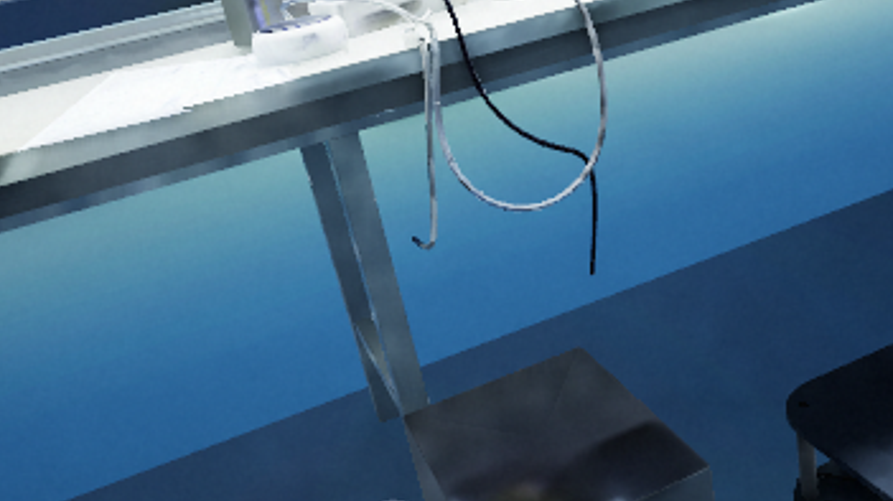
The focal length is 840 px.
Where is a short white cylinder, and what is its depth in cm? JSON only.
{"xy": [286, 34], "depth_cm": 73.4}
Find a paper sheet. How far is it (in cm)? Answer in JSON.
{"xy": [159, 90], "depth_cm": 74.2}
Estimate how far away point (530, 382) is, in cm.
114.5
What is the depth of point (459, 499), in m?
0.95
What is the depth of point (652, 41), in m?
1.18
